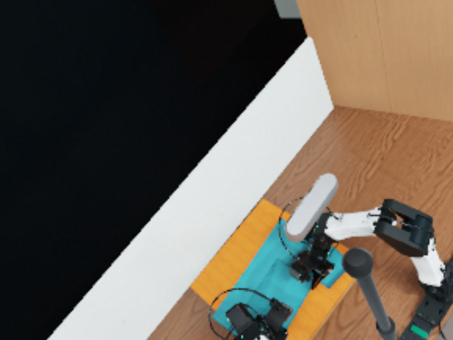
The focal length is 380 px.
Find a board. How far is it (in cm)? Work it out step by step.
Pixel: (240, 243)
Endpoints: (202, 298), (275, 207)
Size in pixels = sqrt((275 - 202)^2 + (298 - 207)^2) = 117 px
Physical size ≈ 43.3 cm
Depth = focal length * physical size / size in pixels = 380 * 43.3 / 117 = 140.6 cm
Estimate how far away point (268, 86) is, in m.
1.408
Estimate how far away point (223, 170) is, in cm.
141.0
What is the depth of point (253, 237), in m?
1.428
